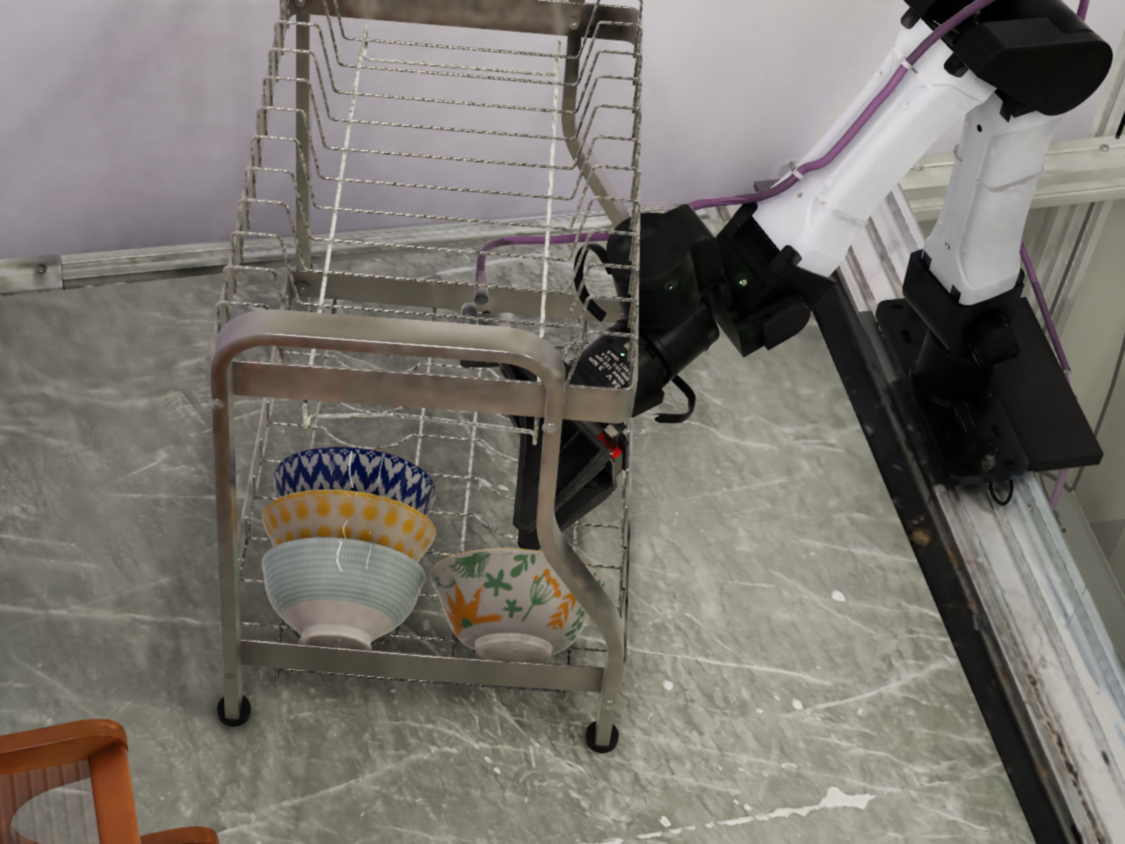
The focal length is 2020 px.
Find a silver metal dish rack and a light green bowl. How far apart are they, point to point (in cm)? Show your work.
Silver metal dish rack: at (277, 325), depth ≈ 111.7 cm
Light green bowl: at (307, 595), depth ≈ 137.0 cm
Difference in the image plane ≈ 17.1 cm
Depth difference = 137.0 - 111.7 = 25.3 cm
Total distance = √(difference in the image plane² + depth difference²) = √(17.1² + 25.3²) = 30.5 cm
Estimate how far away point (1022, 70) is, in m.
1.335
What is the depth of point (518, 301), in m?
1.638
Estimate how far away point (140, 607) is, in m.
1.489
